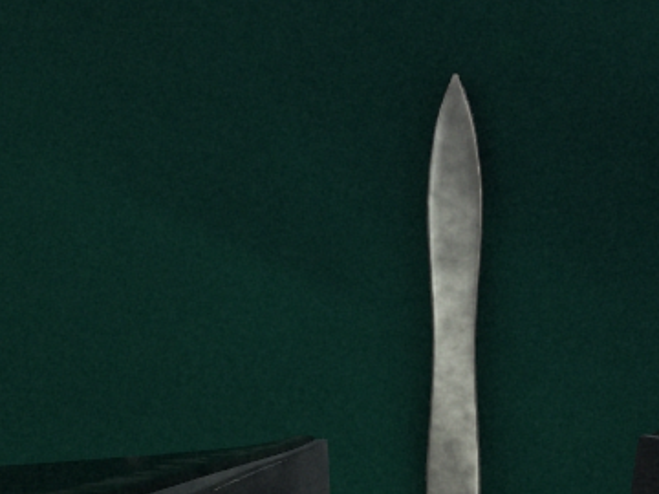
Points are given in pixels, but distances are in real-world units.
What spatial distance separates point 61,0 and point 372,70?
43 millimetres

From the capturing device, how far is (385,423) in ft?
0.423

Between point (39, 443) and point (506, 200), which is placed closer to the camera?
point (506, 200)

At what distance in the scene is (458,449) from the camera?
12.2cm

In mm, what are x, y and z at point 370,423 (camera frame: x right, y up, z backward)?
(7, -28, -129)

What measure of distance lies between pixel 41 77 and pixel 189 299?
38 mm

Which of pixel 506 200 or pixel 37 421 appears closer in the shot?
pixel 506 200

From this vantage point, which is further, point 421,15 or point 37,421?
point 37,421

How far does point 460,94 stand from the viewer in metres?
0.108

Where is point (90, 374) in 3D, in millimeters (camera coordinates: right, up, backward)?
(-37, -20, -132)

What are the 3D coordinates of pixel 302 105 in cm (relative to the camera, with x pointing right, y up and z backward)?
(-0.4, 2.0, -11.4)

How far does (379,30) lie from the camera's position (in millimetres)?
109

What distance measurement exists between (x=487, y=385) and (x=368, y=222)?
1.28 inches

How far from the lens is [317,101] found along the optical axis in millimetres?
113

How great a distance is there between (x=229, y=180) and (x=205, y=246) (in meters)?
0.011

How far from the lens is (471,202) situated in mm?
112

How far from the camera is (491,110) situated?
4.35 inches

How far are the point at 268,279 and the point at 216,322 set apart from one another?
0.011 meters

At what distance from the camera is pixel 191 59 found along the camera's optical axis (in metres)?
0.114

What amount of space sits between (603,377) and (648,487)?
0.148ft

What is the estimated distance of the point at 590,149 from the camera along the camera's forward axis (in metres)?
0.111
